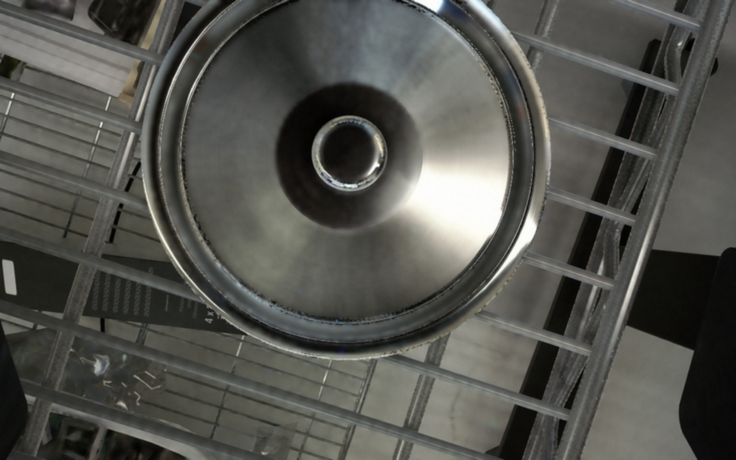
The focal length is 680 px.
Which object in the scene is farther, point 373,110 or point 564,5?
point 564,5

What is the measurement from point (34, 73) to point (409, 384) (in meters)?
0.642

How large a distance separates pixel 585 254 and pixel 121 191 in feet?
2.412

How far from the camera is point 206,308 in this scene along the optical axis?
26.04 inches

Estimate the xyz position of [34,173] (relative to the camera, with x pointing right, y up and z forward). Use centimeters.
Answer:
(-9.4, 1.6, 19.1)

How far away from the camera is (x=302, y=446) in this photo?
79.0 centimetres

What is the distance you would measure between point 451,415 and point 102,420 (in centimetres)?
46.3

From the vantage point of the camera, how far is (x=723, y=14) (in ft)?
0.638

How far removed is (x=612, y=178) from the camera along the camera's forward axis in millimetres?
844

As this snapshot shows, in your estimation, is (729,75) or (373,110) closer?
(373,110)

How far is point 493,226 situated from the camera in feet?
0.551

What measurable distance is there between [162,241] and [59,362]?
64mm

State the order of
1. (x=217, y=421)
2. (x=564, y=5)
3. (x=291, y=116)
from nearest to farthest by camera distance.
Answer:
(x=291, y=116) < (x=217, y=421) < (x=564, y=5)

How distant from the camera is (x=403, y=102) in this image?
0.536 feet

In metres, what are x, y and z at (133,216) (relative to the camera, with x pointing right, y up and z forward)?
(-0.310, 0.018, 0.898)

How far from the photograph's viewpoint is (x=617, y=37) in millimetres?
914

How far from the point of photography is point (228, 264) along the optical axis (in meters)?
0.165
